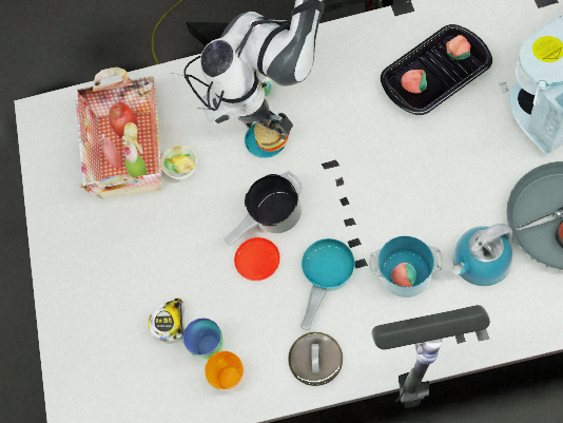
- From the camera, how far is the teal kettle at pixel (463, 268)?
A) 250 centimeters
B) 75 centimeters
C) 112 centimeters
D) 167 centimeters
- D) 167 centimeters
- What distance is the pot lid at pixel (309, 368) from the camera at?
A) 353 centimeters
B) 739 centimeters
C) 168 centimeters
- C) 168 centimeters
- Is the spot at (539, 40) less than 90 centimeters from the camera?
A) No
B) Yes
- A) No
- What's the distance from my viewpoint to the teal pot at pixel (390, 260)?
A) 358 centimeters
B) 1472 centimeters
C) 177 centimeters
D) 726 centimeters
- C) 177 centimeters
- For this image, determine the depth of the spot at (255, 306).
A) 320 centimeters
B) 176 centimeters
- B) 176 centimeters
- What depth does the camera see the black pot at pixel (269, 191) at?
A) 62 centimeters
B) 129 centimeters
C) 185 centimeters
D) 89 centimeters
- C) 185 centimeters
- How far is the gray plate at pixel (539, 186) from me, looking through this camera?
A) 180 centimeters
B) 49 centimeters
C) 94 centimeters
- A) 180 centimeters
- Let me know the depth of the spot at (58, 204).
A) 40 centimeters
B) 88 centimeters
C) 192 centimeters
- C) 192 centimeters
